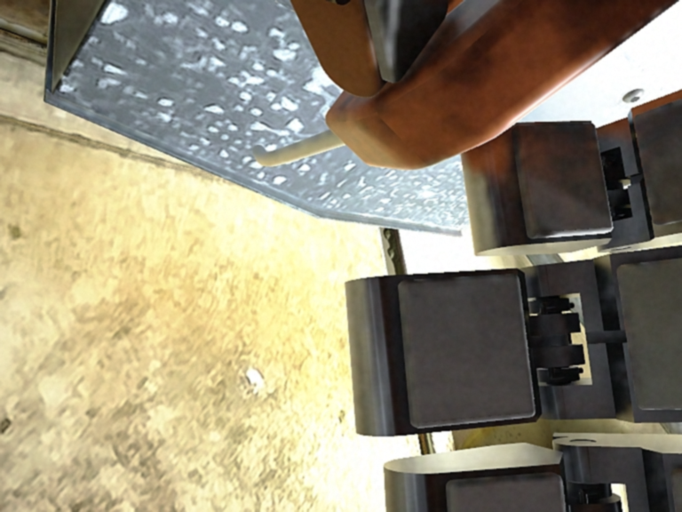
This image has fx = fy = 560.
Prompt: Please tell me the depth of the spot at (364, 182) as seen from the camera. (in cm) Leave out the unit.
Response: 48.7

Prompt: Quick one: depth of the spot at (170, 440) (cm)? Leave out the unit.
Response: 49.4

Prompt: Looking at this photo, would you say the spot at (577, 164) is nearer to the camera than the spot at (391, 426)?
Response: no

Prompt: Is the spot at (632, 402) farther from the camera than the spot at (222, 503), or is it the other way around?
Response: spot at (222, 503)

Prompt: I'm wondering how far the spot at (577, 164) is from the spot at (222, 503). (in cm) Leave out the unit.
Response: 47.5

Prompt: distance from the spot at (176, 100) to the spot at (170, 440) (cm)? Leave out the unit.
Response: 29.1

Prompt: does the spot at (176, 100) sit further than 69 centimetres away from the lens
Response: no

